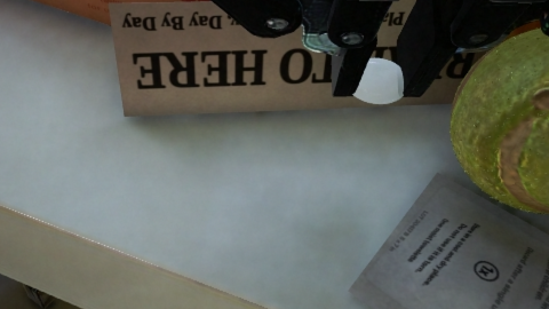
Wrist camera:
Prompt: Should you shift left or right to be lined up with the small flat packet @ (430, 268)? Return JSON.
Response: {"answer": "right"}

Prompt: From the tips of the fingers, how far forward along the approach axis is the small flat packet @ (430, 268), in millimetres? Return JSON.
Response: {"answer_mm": 10}

